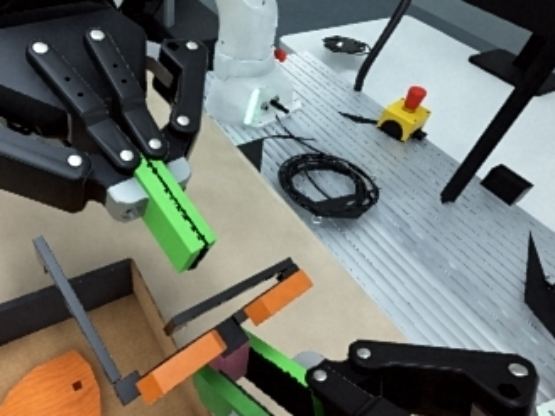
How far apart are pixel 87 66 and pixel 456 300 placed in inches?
25.51

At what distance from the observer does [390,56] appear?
4.371 feet

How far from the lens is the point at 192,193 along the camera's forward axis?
535 mm

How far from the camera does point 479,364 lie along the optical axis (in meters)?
0.152

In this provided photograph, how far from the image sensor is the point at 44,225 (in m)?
0.446

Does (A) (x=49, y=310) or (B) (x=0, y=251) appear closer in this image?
(A) (x=49, y=310)

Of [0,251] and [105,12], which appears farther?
[0,251]

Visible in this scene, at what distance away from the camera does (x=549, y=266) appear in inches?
30.20

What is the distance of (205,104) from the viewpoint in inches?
35.55

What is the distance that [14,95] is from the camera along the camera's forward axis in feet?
0.474

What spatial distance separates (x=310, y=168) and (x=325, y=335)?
0.428m

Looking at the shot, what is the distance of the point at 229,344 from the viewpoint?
0.158 m

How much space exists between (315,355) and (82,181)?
0.114m

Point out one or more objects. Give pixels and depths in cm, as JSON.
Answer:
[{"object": "emergency stop button", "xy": [405, 122], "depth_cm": 91.7}, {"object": "glasses", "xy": [193, 355], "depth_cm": 13.4}, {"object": "beard", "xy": [51, 401], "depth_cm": 31.3}, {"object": "cables", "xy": [280, 175], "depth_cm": 75.8}]

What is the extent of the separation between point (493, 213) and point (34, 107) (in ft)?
2.763

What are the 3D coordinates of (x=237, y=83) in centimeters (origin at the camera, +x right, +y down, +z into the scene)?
(-8.9, -25.1, 82.3)

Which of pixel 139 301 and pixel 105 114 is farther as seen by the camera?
pixel 139 301

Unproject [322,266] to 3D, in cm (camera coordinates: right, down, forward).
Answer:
(4.7, 7.0, 49.7)
